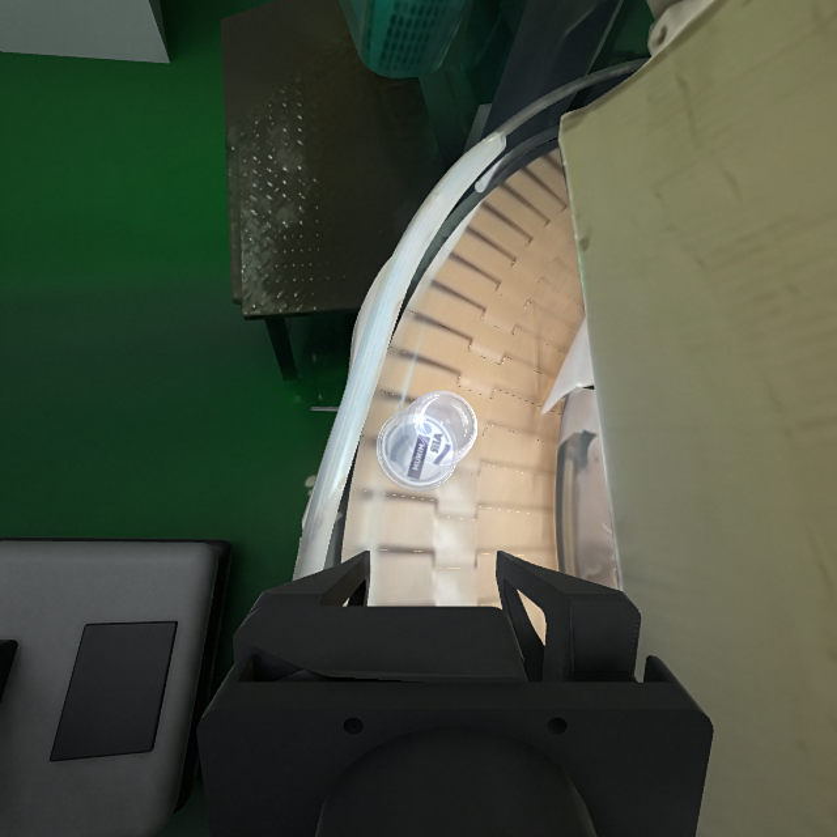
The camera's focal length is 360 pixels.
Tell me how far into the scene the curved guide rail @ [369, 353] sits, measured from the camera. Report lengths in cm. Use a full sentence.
The range from the camera to the curved guide rail @ [369, 353] is 24.8 centimetres.
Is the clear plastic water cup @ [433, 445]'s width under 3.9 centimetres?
No
